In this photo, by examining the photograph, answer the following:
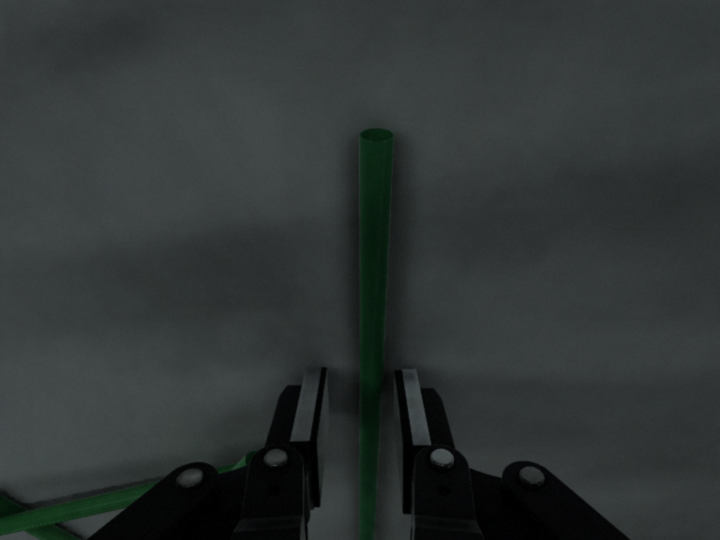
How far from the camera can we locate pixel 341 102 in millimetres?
99

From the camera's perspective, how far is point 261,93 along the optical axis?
0.099 m

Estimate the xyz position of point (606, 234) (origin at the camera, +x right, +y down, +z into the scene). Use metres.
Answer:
(0.061, -0.009, 0.118)

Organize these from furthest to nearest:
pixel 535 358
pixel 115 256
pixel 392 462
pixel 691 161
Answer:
1. pixel 392 462
2. pixel 535 358
3. pixel 115 256
4. pixel 691 161

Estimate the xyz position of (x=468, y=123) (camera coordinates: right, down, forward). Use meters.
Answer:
(0.023, -0.031, 0.102)

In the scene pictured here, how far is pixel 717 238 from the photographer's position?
11.8 cm

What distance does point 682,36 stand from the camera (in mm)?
90

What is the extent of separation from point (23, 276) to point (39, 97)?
2.17 inches

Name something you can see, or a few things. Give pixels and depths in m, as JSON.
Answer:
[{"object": "green straw", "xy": [377, 161], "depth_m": 0.100}]

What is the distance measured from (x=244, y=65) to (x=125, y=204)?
0.047 meters

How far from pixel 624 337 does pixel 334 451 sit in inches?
4.30

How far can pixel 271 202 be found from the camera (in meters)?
0.115

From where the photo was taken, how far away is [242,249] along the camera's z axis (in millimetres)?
124

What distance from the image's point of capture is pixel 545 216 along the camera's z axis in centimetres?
11.5

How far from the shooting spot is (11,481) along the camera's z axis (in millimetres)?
203

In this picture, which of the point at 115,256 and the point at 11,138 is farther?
the point at 115,256

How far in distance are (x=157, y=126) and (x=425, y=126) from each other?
58 mm

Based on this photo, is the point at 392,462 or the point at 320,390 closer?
the point at 320,390
